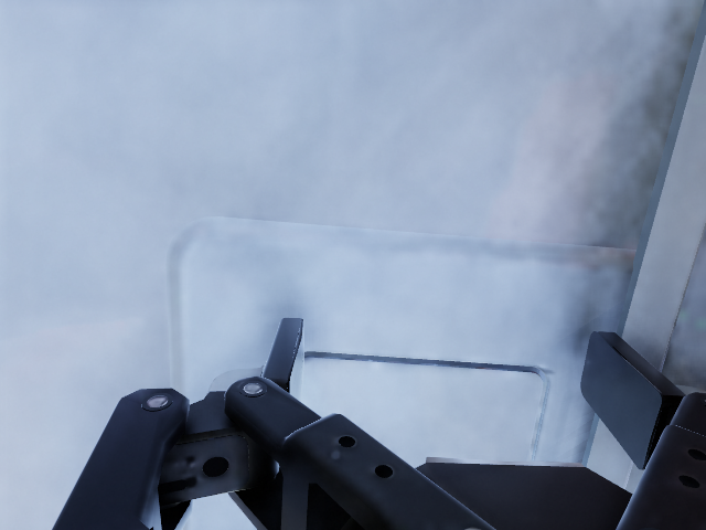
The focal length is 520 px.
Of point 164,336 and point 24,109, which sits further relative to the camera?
point 164,336

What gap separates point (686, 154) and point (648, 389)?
64mm

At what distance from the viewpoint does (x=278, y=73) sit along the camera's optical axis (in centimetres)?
14.5

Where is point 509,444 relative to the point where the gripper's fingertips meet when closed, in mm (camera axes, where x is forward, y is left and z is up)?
(7, -26, -39)

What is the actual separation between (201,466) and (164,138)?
0.303ft

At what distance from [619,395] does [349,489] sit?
9.3 cm

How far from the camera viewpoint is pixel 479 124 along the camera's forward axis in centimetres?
14.9

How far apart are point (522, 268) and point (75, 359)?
0.485ft

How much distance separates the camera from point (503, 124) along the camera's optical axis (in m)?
0.149

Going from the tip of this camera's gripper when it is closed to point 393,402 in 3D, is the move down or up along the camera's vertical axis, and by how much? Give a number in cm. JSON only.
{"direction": "down", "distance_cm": 2.3}

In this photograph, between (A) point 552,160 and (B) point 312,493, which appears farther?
(A) point 552,160

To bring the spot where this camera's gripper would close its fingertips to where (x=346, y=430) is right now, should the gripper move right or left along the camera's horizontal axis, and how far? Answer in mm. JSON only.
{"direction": "left", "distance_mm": 29}

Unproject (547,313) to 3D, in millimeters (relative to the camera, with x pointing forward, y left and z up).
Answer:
(164, -62, -15)

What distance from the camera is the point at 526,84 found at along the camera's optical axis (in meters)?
0.146

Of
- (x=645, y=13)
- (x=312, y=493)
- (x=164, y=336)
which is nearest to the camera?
(x=312, y=493)

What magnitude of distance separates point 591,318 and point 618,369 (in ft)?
0.091

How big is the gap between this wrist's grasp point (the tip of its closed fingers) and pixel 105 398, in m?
0.114

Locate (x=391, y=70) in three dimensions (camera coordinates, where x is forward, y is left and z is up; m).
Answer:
(0.144, -0.011, 0.054)

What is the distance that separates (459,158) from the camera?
152mm

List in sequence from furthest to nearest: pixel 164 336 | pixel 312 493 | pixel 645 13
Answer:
1. pixel 164 336
2. pixel 645 13
3. pixel 312 493

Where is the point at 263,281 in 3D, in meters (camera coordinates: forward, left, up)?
(0.161, 0.028, -0.005)

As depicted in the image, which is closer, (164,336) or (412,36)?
(412,36)

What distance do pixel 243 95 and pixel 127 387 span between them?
10.4 cm

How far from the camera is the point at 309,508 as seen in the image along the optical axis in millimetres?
91

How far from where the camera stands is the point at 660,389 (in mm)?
124

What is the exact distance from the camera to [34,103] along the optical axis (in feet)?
0.482

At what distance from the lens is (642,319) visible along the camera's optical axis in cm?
15.4
